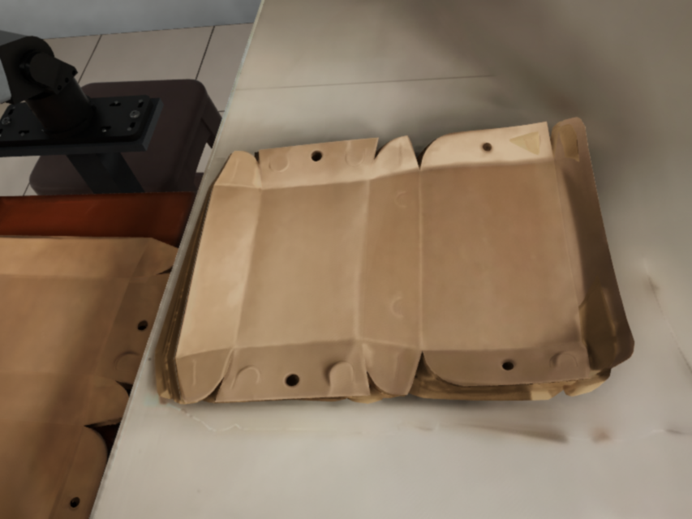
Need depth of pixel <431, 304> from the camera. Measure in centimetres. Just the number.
55.8
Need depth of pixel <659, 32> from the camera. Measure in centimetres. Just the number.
72.1
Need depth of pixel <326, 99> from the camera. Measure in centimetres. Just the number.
75.0
